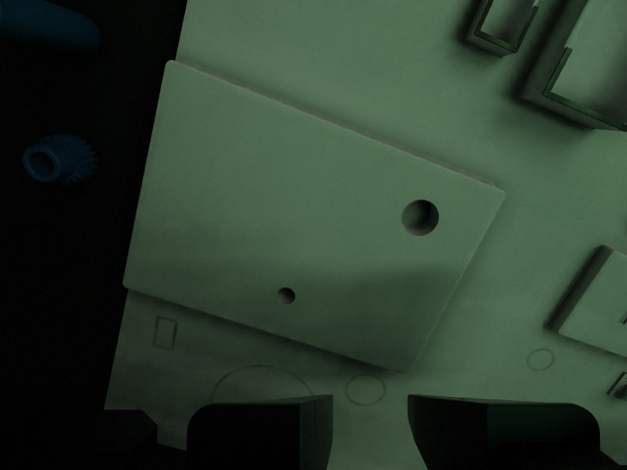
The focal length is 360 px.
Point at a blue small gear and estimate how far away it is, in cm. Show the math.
Pixel: (42, 165)
Edges: (57, 134), (62, 185)
Size in pixels = sqrt((62 - 57)^2 + (185 - 134)^2) = 51 px
Actual size: about 2.3 cm
Distance from the camera = focal length * actual size / size in pixels = 360 * 2.3 / 51 = 16.2 cm
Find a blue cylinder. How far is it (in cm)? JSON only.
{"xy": [25, 27], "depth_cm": 11.7}
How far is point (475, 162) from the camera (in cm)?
16.5
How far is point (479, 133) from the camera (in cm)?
16.1
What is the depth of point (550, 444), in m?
0.090
